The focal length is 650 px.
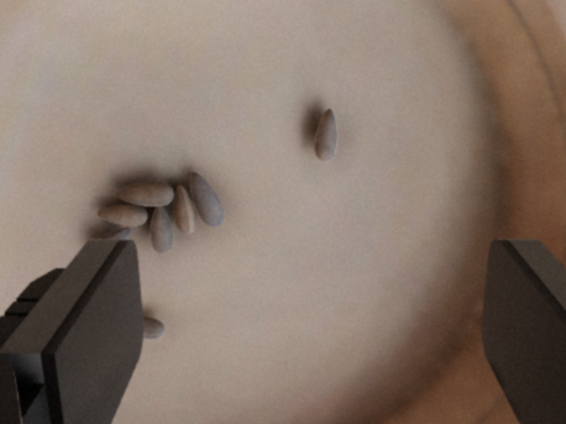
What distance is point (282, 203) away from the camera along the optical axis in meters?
0.180

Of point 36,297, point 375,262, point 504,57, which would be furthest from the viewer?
point 375,262

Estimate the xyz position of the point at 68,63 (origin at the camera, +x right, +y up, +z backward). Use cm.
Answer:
(-5.5, 3.8, -16.9)

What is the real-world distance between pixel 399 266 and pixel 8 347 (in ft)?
0.426

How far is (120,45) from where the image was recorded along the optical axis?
0.548 ft

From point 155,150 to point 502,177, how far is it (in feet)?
0.313

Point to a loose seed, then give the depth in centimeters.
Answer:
(321, 139), 17.0 centimeters

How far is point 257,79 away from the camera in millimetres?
170

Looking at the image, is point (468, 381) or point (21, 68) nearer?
point (21, 68)

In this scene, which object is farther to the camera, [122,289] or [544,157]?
[544,157]

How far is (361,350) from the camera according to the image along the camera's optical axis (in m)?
0.198

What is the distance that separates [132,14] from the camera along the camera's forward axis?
165 mm

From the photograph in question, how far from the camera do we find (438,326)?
7.73 inches

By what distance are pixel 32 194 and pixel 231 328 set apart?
67mm

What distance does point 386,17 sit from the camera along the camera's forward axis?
0.166 meters

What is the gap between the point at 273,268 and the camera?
18.6 centimetres

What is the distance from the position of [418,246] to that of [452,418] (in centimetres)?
5.3

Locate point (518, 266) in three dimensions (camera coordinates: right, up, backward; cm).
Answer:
(3.5, -0.8, -9.6)
